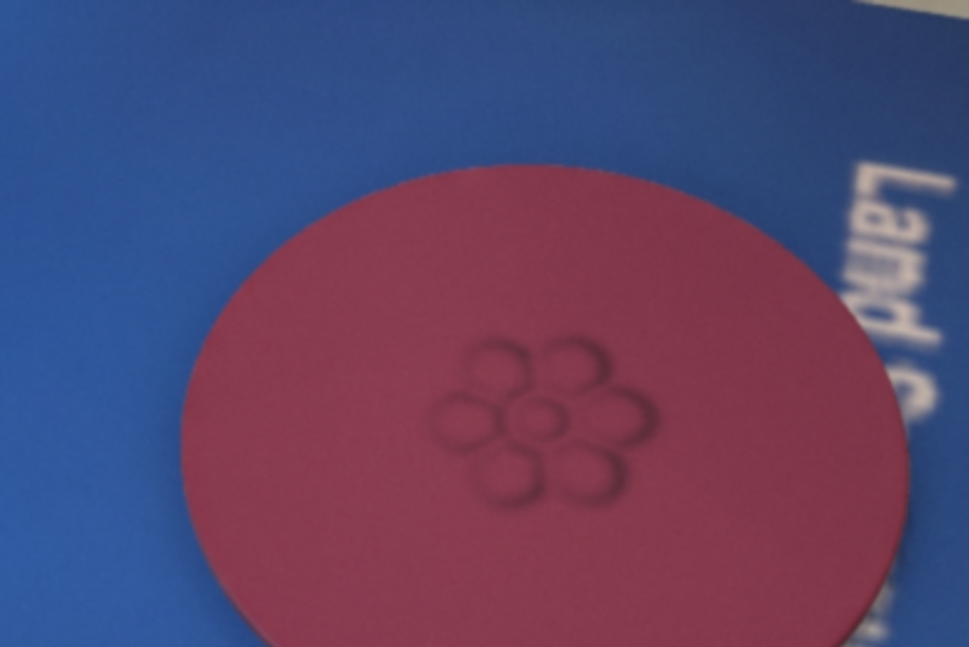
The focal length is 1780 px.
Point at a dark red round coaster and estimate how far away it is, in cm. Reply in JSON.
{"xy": [610, 387], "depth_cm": 22.4}
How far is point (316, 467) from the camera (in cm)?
21.7
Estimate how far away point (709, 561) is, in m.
0.208
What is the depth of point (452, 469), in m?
0.216
